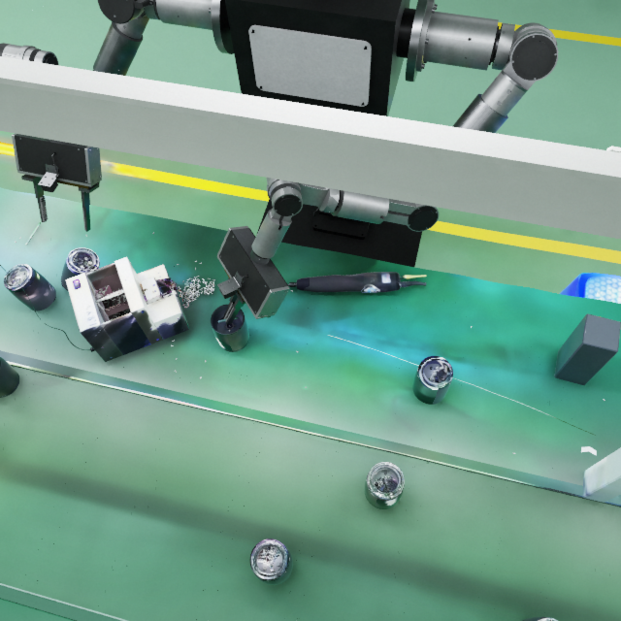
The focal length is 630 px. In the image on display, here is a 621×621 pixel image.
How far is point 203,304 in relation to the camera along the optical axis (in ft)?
4.528

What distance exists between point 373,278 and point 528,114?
1643 millimetres

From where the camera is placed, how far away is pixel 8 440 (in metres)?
1.261

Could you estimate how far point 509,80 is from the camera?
3.367 feet

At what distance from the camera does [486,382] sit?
1270 mm

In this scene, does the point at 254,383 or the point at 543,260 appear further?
the point at 543,260

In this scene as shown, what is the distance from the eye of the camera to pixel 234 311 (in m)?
1.224

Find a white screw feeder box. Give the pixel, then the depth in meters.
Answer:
[143, 299], 1.243 meters

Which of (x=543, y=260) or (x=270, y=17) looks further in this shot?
(x=543, y=260)

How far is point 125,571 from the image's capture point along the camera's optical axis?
1138mm

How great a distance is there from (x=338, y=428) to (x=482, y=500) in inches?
11.88

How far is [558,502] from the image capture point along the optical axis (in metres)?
1.165

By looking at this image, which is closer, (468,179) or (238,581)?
(468,179)

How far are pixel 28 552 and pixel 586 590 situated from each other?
1008mm

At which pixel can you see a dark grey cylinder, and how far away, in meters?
(378, 493), 1.094 meters

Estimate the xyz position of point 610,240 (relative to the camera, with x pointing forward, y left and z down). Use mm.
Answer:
(2297, -1103, -258)

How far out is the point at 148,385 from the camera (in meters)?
1.295

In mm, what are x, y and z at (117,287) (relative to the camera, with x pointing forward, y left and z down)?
(1307, 403, -48)

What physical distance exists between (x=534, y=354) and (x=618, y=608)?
480mm

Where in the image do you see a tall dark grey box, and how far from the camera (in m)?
[581, 368], 1.198 m

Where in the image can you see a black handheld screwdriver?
(379, 283)
